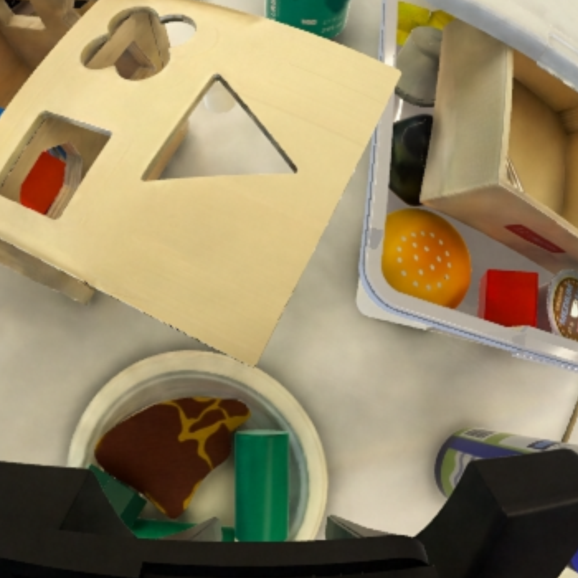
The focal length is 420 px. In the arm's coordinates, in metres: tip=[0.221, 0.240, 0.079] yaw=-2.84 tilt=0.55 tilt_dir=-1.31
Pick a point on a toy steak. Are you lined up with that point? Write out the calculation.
Toy steak: pixel (187, 440)
Where the gripper would land: (269, 489)
Offset right in the image: about -0.045 m
Offset up in the image: about 0.023 m
Image right, in the arm's axes = (cos(yaw), sin(yaw)) = (cos(-2.84), sin(-2.84)) = (-0.955, -0.297)
Image up, in the arm's axes = (-sin(yaw), cos(yaw)) = (0.297, -0.955)
Move = offset right * image right + offset up * image up = -0.045 * (-0.955, -0.297) + 0.023 * (0.297, -0.955) = (0.050, -0.009) m
Goal = tip + move = (0.221, 0.240) + (0.050, -0.009) = (0.271, 0.231) m
Length of the move = sqrt(0.050^2 + (-0.009)^2) = 0.051 m
Lined up (within 0.02 m)? 0.051 >= 0.02, so no
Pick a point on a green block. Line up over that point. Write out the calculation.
Green block: pixel (253, 461)
Where the gripper would land: (269, 489)
Offset right in the image: about -0.008 m
Offset up in the image: about 0.015 m
Image right, in the arm's axes = (cos(yaw), sin(yaw)) = (cos(-2.84), sin(-2.84)) = (-0.955, -0.297)
Image up, in the arm's axes = (-sin(yaw), cos(yaw)) = (0.297, -0.955)
Move = offset right * image right + offset up * image up = -0.008 * (-0.955, -0.297) + 0.015 * (0.297, -0.955) = (0.012, -0.012) m
Goal = tip + move = (0.221, 0.240) + (0.012, -0.012) = (0.233, 0.228) m
Length of the move = sqrt(0.012^2 + (-0.012)^2) = 0.017 m
Lined up before the move (within 0.02 m)? 0.017 < 0.02, so yes
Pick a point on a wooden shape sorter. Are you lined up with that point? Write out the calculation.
Wooden shape sorter: pixel (124, 246)
Where the gripper would land: (269, 489)
Offset right in the image: about -0.045 m
Offset up in the image: about 0.097 m
Image right, in the arm's axes = (cos(yaw), sin(yaw)) = (cos(-2.84), sin(-2.84)) = (-0.955, -0.297)
Image up, in the arm's axes = (-sin(yaw), cos(yaw)) = (0.297, -0.955)
Move = offset right * image right + offset up * image up = -0.045 * (-0.955, -0.297) + 0.097 * (0.297, -0.955) = (0.072, -0.079) m
Goal = tip + move = (0.221, 0.240) + (0.072, -0.079) = (0.293, 0.161) m
Length of the move = sqrt(0.072^2 + (-0.079)^2) = 0.107 m
Lined up (within 0.02 m)? 0.107 >= 0.02, so no
